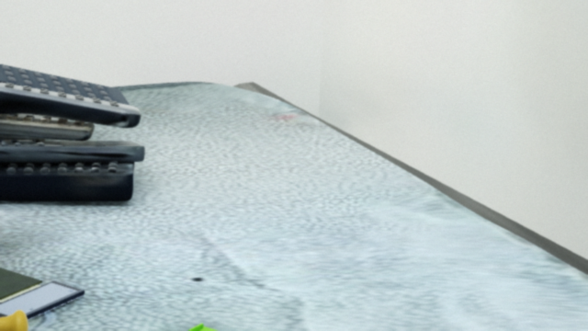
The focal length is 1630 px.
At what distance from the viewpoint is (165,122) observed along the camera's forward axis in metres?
1.30

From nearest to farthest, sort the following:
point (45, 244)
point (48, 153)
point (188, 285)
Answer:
point (188, 285) < point (45, 244) < point (48, 153)

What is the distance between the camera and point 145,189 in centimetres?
111.8

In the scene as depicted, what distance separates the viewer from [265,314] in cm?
89.6

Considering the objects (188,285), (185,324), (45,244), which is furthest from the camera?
(45,244)

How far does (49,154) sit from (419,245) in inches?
10.07

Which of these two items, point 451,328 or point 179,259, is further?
point 179,259

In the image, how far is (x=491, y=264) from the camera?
993mm

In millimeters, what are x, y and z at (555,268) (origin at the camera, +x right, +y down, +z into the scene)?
(159, 63, 990)

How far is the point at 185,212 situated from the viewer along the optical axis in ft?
3.51

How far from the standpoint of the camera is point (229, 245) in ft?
3.31

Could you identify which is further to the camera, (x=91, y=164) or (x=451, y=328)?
(x=91, y=164)

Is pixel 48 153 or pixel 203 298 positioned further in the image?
pixel 48 153

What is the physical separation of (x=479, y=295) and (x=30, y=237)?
0.28m

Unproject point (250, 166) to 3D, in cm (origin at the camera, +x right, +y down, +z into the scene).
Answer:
(-3.2, 0.1, 118.6)

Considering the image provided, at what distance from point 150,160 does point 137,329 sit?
1.111 feet

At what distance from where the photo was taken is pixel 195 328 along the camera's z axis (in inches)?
33.40

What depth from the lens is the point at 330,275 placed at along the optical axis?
96.3 cm

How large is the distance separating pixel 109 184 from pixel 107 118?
0.182 feet

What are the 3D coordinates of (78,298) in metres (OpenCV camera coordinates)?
(-0.120, 0.074, 0.908)

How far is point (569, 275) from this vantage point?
97.9cm

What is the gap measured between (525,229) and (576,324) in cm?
18.6

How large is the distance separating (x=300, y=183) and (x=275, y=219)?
8.9 cm
